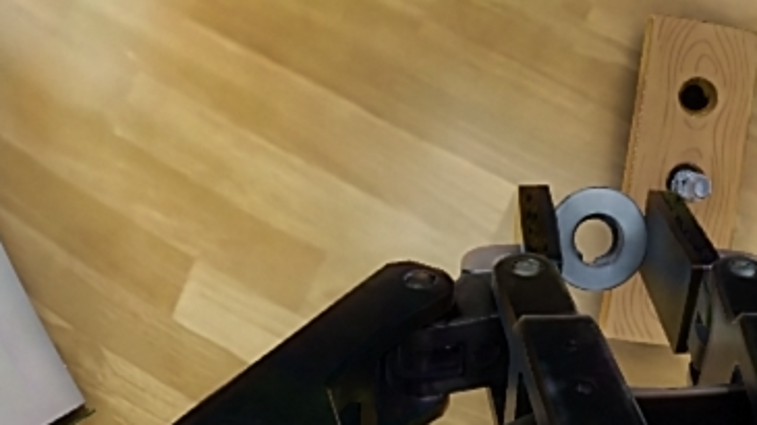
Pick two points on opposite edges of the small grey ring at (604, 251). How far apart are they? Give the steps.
Real size ≈ 2.4 cm
Edges: (598, 186), (608, 289)
Size in pixels = √((608 - 598)² + (289 - 186)²) = 103 px
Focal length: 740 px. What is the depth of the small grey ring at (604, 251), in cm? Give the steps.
Distance = focal length · real size / size in pixels = 740 · 2.4 / 103 = 17.2 cm
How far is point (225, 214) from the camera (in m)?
0.271
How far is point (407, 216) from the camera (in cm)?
27.0
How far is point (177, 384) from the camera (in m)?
0.268
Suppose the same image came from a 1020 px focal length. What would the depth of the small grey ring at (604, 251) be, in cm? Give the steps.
Distance = focal length · real size / size in pixels = 1020 · 2.4 / 103 = 23.8 cm
